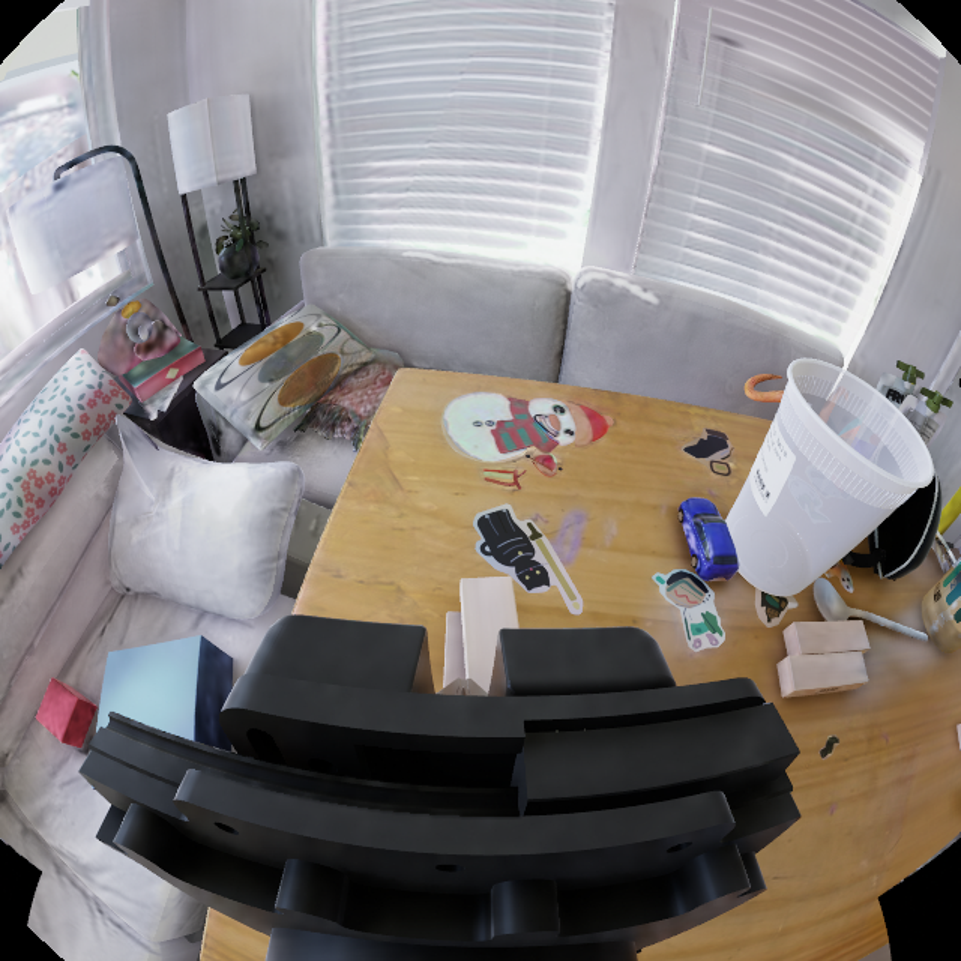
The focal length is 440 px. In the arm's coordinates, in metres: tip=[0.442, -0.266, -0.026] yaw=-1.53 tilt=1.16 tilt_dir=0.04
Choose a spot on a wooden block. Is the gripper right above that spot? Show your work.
Wooden block: at (834, 679)
Where the gripper would land: (462, 706)
Error right in the image ≈ 0.239 m
Error up in the image ≈ -0.002 m
Image right, in the arm's axes = (cos(yaw), sin(yaw)) = (cos(-1.53), sin(-1.53)) = (0.041, -0.999)
Image up, in the arm's axes = (-sin(yaw), cos(yaw)) = (0.999, 0.041)
Move = error right * image right + error up * image up = 0.239 * (0.041, -0.999) + (-0.002) * (0.999, 0.041) = (0.008, -0.239) m
Goal = tip + move = (0.442, -0.266) + (0.008, -0.239) = (0.450, -0.505) m
Distance to move = sqrt(0.008^2 + (-0.239)^2) = 0.239 m
Lined up (within 0.02 m)? 0.239 >= 0.02, so no
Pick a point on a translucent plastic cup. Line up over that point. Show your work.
Translucent plastic cup: at (813, 514)
Where the gripper would land: (462, 706)
Error right in the image ≈ 0.196 m
Error up in the image ≈ 0.079 m
Image right, in the arm's axes = (cos(yaw), sin(yaw)) = (cos(-1.53), sin(-1.53)) = (0.041, -0.999)
Image up, in the arm's axes = (-sin(yaw), cos(yaw)) = (0.999, 0.041)
Move = error right * image right + error up * image up = 0.196 * (0.041, -0.999) + 0.079 * (0.999, 0.041) = (0.087, -0.193) m
Goal = tip + move = (0.442, -0.266) + (0.087, -0.193) = (0.529, -0.459) m
Distance to move = sqrt(0.087^2 + (-0.193)^2) = 0.212 m
Lined up before moving (within 0.02 m)? 0.212 >= 0.02, so no
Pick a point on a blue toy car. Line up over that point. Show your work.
Blue toy car: at (713, 535)
Where the gripper would land: (462, 706)
Error right in the image ≈ 0.167 m
Error up in the image ≈ 0.112 m
Image right, in the arm's axes = (cos(yaw), sin(yaw)) = (cos(-1.53), sin(-1.53)) = (0.041, -0.999)
Image up, in the arm's axes = (-sin(yaw), cos(yaw)) = (0.999, 0.041)
Move = error right * image right + error up * image up = 0.167 * (0.041, -0.999) + 0.112 * (0.999, 0.041) = (0.119, -0.162) m
Goal = tip + move = (0.442, -0.266) + (0.119, -0.162) = (0.561, -0.428) m
Distance to move = sqrt(0.119^2 + (-0.162)^2) = 0.201 m
Lined up before moving (within 0.02 m)? 0.201 >= 0.02, so no
